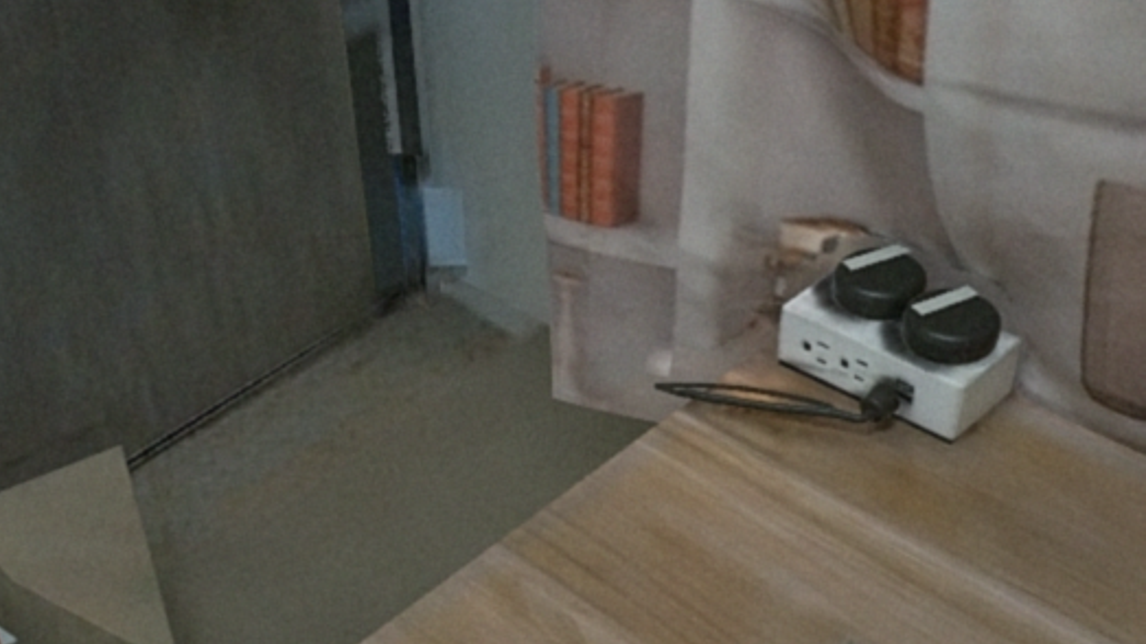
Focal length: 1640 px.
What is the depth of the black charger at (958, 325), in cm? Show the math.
Real size ≈ 6.0 cm
Endpoints: (903, 333), (1001, 320)
Apparent size = √((1001 - 903)² + (333 - 320)²) = 99 px
Depth = focal length × real size / apparent size = 1640 × 6.0 / 99 = 99.4 cm
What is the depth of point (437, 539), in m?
2.29
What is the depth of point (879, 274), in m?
1.07
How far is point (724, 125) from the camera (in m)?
1.11
